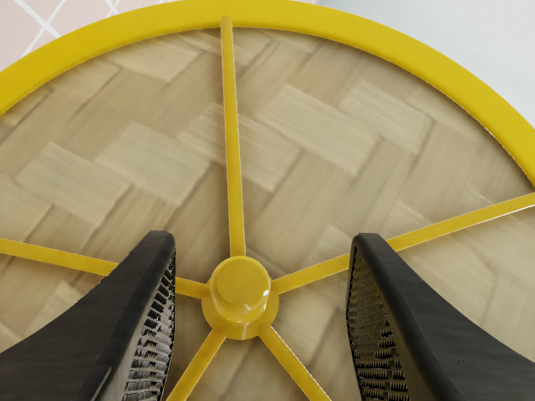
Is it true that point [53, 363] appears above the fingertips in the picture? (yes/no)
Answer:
No.
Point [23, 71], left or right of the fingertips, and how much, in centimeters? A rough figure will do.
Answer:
The lateral shift required before the jaws line up with point [23, 71] is 8 cm to the left.
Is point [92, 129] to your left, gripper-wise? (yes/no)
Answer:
Yes
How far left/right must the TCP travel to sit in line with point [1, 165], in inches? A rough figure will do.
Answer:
In the left-right direction, point [1, 165] is displaced from the claw by 3 in to the left.
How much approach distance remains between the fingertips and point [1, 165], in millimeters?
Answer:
Counting only the direction the gripper points, point [1, 165] is ahead of the jaw tips by 49 mm.
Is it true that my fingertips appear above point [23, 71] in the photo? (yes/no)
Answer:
No.
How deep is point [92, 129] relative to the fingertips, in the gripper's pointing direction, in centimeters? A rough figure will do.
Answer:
The forward offset of point [92, 129] from the gripper's fingertips along the approach axis is 6 cm.
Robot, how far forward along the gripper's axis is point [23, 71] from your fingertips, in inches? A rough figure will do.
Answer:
The remaining forward travel before the fingers are even with point [23, 71] is 3 in.
